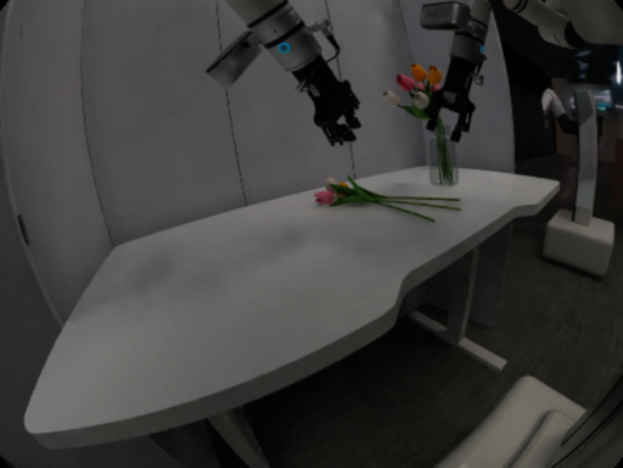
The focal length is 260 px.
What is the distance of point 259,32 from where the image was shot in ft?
0.768

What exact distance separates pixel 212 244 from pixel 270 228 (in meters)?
0.116

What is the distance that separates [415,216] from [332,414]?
30.65 inches

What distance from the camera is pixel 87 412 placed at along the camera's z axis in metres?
0.120

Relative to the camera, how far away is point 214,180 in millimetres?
690

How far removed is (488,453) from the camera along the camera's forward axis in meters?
0.315

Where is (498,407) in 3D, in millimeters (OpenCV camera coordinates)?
(445, 413, 420)

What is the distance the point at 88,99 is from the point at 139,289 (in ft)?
1.844

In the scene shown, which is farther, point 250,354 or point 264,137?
point 264,137

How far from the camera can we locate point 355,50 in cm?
80.5

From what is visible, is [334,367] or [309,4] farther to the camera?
[334,367]

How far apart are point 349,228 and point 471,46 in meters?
0.390

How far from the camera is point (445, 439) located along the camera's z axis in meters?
0.597

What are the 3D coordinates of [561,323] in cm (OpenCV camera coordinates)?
(126.2, 45.2, 84.8)

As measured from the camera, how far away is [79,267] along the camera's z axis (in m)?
0.349

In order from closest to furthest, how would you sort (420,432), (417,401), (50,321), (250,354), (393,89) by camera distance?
(250,354) < (50,321) < (420,432) < (417,401) < (393,89)

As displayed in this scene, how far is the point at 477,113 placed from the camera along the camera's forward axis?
2.664ft
